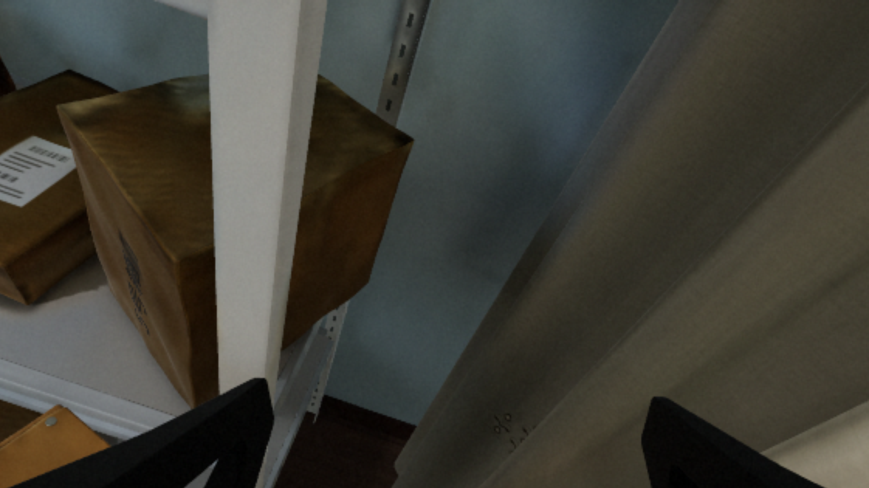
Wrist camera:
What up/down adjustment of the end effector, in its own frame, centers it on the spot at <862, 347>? 7.5 cm down.
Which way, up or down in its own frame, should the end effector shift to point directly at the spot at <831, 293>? Down.
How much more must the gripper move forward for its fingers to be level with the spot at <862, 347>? About 14.8 cm.
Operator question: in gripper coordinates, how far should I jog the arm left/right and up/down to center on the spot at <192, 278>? 20.3 cm left, then 8.8 cm down.
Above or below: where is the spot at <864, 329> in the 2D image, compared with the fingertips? Above.
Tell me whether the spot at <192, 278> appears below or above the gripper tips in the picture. Above.
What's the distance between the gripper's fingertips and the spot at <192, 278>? About 31.6 cm.
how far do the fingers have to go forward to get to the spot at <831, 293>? About 16.6 cm.
